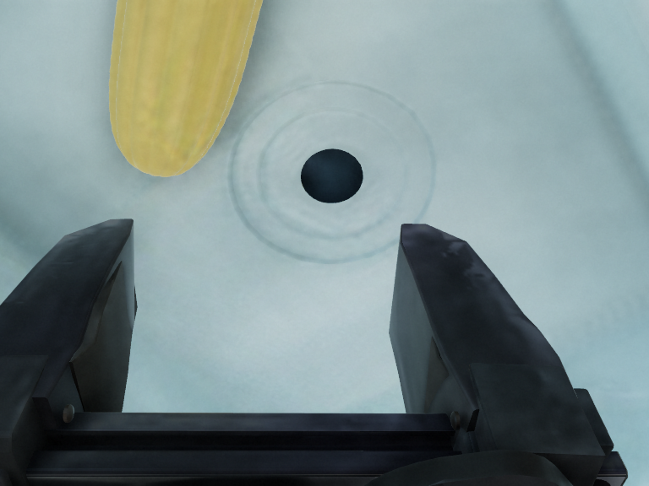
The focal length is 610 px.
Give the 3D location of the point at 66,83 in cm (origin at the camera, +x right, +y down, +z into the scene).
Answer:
(-7.2, -4.4, 16.5)

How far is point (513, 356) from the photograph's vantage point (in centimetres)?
8.9

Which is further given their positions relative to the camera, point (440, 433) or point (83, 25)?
point (83, 25)

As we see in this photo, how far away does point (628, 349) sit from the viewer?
0.195 m

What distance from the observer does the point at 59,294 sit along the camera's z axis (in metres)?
0.094

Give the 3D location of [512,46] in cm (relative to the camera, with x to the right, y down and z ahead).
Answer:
(4.8, -5.1, 16.0)

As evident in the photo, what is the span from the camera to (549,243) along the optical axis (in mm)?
189

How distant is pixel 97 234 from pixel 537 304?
0.475 ft

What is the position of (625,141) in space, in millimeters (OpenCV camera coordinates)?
(82, -28, 171)

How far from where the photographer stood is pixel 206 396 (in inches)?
8.61

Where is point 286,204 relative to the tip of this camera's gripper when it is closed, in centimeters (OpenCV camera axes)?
(0.0, -1.8, 6.5)

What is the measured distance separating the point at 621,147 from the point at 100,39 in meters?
0.145

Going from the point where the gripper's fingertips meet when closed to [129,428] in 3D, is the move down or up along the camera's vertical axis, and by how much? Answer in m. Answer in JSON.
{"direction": "down", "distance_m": 0.020}

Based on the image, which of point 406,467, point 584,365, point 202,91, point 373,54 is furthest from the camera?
point 584,365

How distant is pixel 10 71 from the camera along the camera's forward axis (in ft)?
0.534

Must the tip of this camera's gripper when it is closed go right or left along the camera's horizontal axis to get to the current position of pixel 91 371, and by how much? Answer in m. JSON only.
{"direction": "left", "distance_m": 0.023}

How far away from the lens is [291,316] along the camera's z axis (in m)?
0.204

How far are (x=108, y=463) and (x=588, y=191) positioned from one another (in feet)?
0.499

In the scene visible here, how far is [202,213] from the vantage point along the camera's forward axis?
18.5cm

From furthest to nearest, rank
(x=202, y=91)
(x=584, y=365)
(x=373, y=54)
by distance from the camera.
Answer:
(x=584, y=365) > (x=373, y=54) > (x=202, y=91)

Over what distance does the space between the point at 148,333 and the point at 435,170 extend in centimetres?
11.1

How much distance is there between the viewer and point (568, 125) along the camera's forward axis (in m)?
0.170

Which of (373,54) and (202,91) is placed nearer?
(202,91)

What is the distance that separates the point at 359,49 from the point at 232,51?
38 mm

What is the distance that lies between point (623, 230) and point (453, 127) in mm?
62

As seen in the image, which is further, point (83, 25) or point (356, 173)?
point (356, 173)

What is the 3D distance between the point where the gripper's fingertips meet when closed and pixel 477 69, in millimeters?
84
